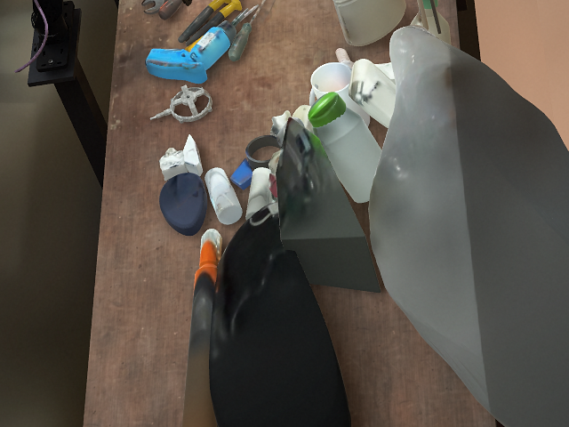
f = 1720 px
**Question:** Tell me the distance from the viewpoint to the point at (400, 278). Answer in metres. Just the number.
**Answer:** 3.00

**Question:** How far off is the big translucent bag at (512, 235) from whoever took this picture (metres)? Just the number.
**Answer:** 2.89

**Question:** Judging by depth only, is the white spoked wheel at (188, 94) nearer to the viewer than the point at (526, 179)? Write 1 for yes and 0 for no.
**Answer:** 0

